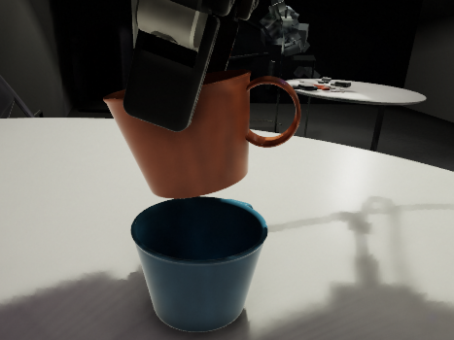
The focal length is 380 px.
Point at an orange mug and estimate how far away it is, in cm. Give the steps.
Position in the image: (182, 168)
Edge pixels: (129, 149), (300, 115)
Size in the image = √((300 − 129)² + (149 − 115)²) = 174 px
True size ≈ 6.9 cm
Depth = focal length × true size ÷ size in the image = 380 × 6.9 ÷ 174 = 15.1 cm
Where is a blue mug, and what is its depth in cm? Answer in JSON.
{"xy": [206, 234], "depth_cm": 19.6}
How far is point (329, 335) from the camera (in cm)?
16.7
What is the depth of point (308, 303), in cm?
18.6
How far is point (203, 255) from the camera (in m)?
0.199
